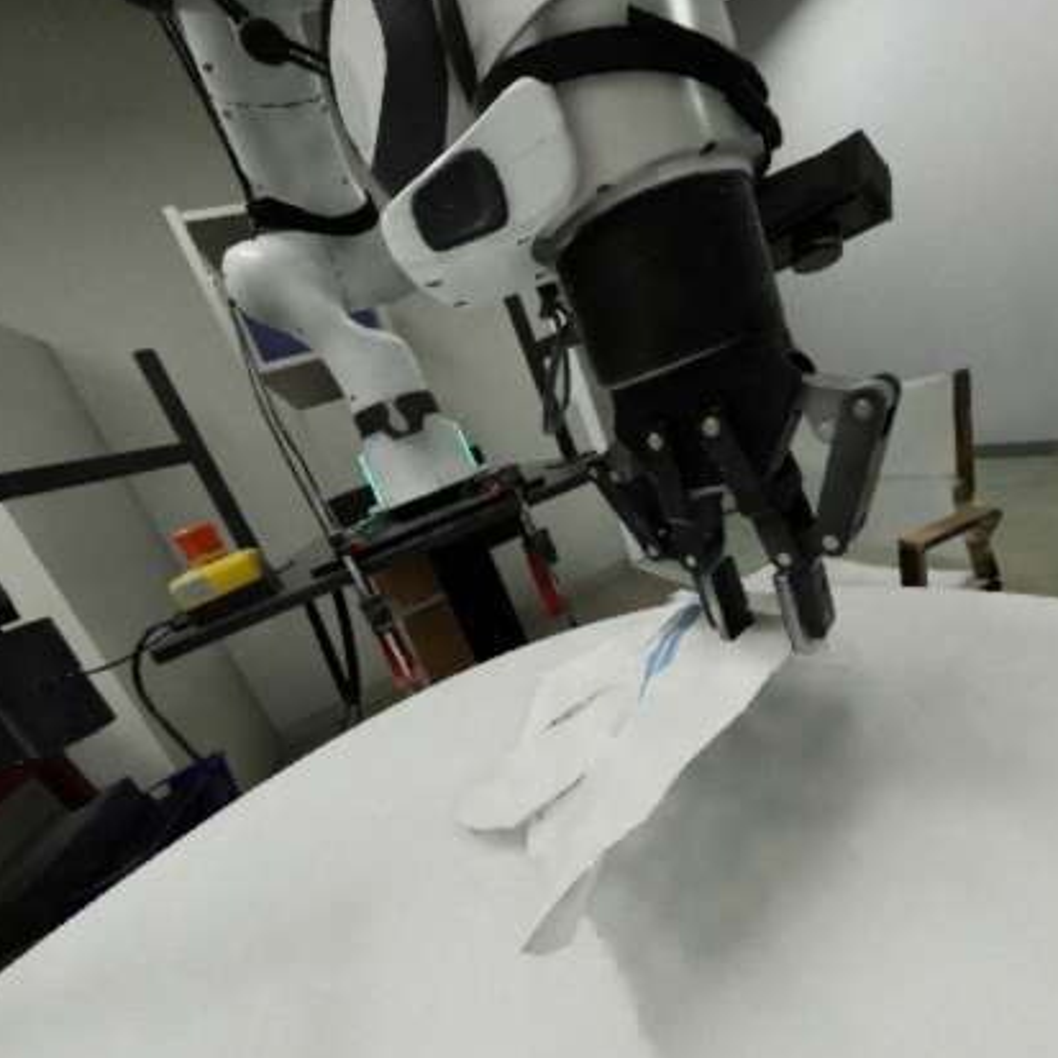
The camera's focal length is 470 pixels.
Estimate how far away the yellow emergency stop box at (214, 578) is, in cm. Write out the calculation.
Physical size: about 7.1 cm
Edges: (205, 556), (230, 614)
Apparent size = sqrt((230 - 205)^2 + (614 - 556)^2) = 63 px
Distance from the camera = focal length * physical size / apparent size = 470 * 7.1 / 63 = 53.0 cm
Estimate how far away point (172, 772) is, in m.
1.349
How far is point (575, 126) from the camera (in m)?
0.135
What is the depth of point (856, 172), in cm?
17.6
